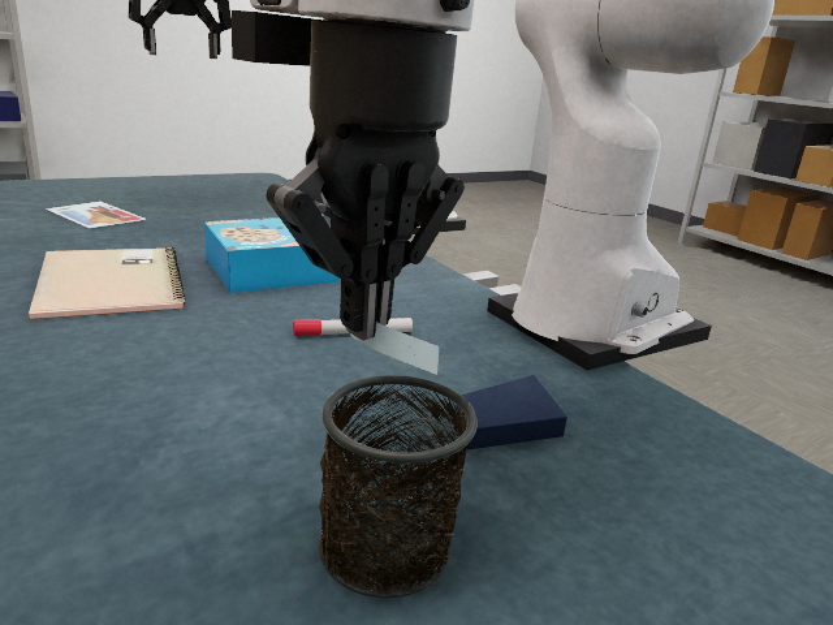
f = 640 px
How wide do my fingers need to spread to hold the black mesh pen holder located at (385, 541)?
Approximately 3.1 inches
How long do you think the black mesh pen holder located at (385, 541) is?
Approximately 5.1 inches
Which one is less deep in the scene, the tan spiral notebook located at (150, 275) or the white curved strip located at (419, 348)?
The white curved strip
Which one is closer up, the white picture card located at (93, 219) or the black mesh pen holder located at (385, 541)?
The black mesh pen holder
